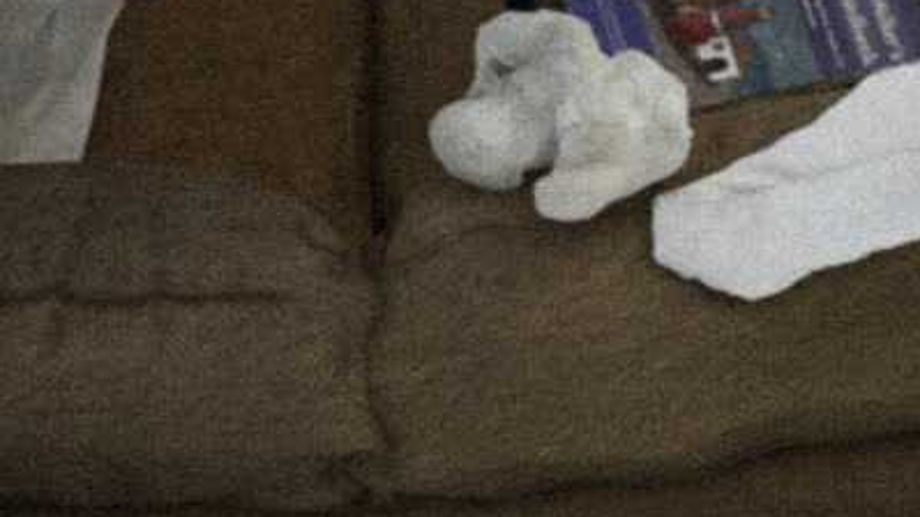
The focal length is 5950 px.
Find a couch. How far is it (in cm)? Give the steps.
Location: (254, 361)
Edges: (201, 170), (201, 500)
Size in pixels = 500 − 170 = 330 px
True size ≈ 20.0 cm
Distance = focal length × true size / size in pixels = 5950 × 20.0 / 330 = 360.6 cm
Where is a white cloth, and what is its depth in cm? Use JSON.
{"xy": [822, 197], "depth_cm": 338.4}
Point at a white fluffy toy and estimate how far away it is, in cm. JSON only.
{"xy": [621, 132], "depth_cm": 339.5}
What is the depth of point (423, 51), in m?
3.956
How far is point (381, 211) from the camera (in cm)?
390.1
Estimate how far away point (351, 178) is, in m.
3.890
